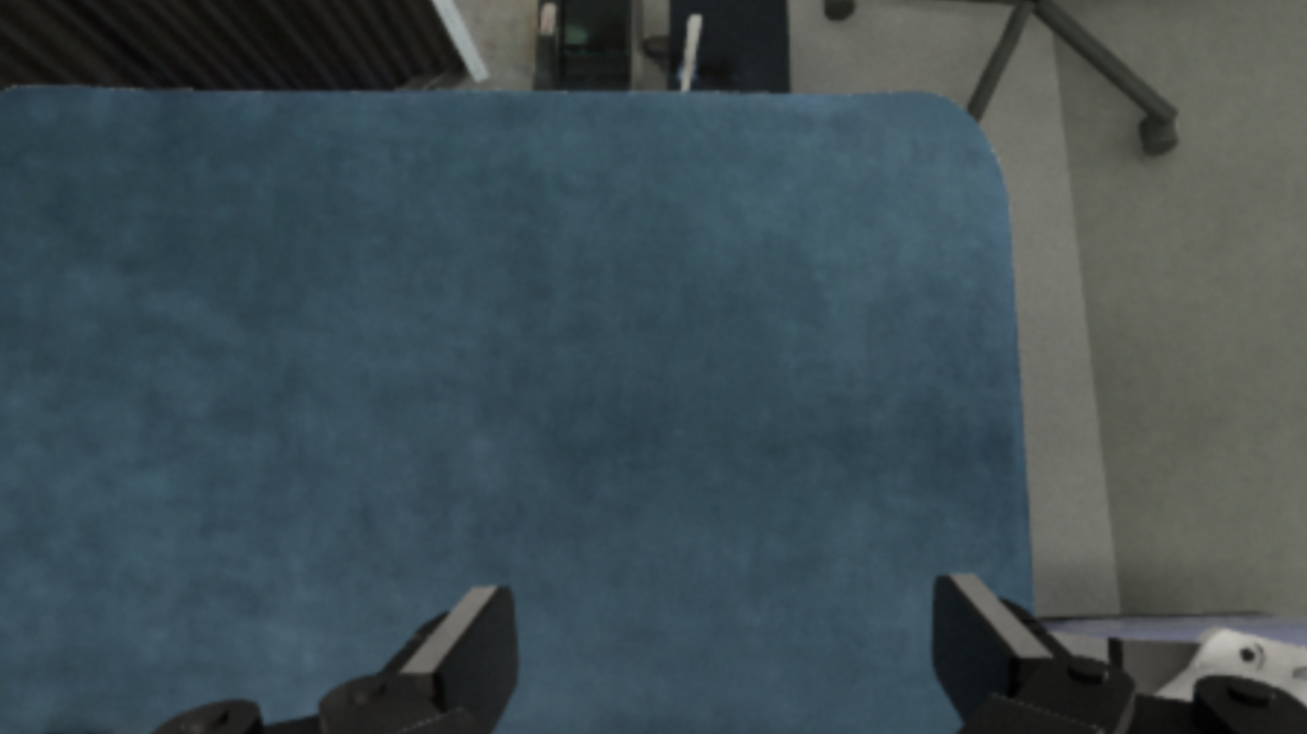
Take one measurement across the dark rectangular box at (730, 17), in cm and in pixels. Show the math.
True size ~ 19.2 cm
Endpoints: (670, 17), (788, 17)
Size in the image = 788 - 670 = 118 px
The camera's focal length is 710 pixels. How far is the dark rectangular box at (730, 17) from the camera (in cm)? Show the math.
Distance from the camera = focal length * true size / size in the image = 710 * 19.2 / 118 = 115.5 cm
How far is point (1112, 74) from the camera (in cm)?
122.4
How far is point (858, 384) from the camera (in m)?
0.451
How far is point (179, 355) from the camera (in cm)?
45.1
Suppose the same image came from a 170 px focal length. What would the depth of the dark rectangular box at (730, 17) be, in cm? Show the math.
Distance from the camera = focal length * true size / size in the image = 170 * 19.2 / 118 = 27.7 cm
